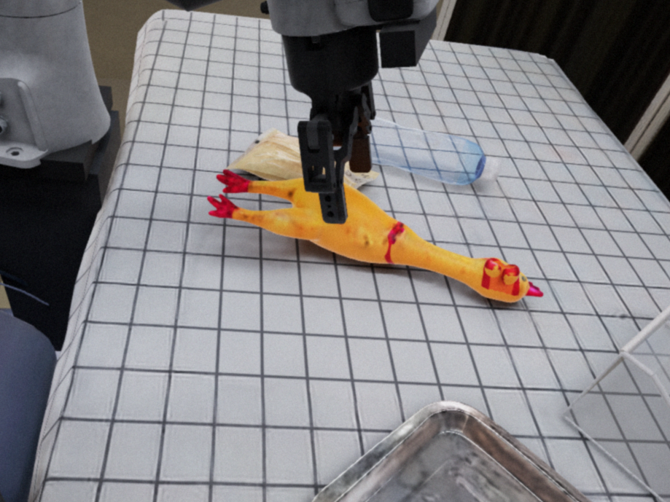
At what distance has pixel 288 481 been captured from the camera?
0.406 m

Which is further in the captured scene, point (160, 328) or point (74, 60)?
point (74, 60)

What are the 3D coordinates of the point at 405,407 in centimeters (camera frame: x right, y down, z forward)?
(5.8, 13.0, 47.5)

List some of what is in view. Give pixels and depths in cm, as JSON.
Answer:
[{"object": "clear blue plastic bottle", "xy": [448, 158], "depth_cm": 69.6}, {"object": "orange rubber chicken", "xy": [386, 241], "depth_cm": 56.1}]

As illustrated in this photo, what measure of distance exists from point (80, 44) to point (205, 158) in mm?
178

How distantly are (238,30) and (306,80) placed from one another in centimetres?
57.4

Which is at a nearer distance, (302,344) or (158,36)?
(302,344)

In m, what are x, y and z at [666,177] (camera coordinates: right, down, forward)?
(0.704, -0.154, 1.299)

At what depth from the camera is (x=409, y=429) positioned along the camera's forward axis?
1.440 feet

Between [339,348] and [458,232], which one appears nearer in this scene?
[339,348]

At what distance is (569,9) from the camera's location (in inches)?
51.85

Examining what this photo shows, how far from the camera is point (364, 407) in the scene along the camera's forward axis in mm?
467

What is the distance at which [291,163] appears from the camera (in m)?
0.654

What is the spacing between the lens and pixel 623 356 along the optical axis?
0.440 meters

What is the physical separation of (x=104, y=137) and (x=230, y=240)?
233 mm

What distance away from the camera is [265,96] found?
820mm

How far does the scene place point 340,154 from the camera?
48.9 cm

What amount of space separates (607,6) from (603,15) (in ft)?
0.058
